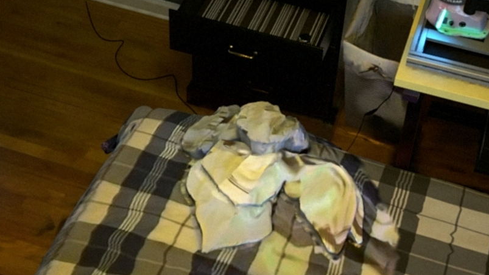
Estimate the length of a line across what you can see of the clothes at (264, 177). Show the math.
Physical size ≈ 51.7 cm
Edges: (187, 177), (352, 178)
Size in the image = √((352 − 187)² + (178 − 177)²) = 165 px
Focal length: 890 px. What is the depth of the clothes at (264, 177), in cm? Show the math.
Depth = focal length × physical size / size in the image = 890 × 51.7 / 165 = 278.9 cm
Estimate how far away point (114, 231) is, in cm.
264.2
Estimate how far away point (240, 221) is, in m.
2.676
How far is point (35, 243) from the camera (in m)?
3.310
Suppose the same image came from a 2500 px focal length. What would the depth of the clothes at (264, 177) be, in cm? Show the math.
Depth = focal length × physical size / size in the image = 2500 × 51.7 / 165 = 783.3 cm
